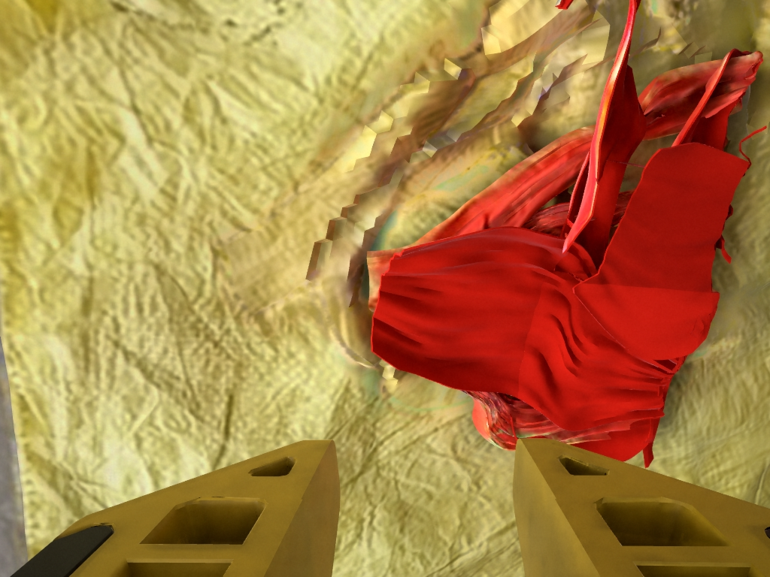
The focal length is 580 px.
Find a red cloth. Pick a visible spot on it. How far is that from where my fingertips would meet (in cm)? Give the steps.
Where the fingertips would meet: pixel (425, 465), depth: about 9.4 cm
Red cloth: pixel (605, 393), depth: about 22.6 cm
Ahead = object depth - fingertip depth = 22.6 - 9.4 = 13.2 cm
Right of the fingertips: about 7.9 cm
Down from the fingertips: about 1.2 cm
Distance = sqrt(ahead^2 + right^2 + down^2) = sqrt(13.2^2 + 7.9^2 + 1.2^2) = 15.4 cm
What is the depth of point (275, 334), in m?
0.206
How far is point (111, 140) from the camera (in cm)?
15.9
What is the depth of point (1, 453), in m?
0.206
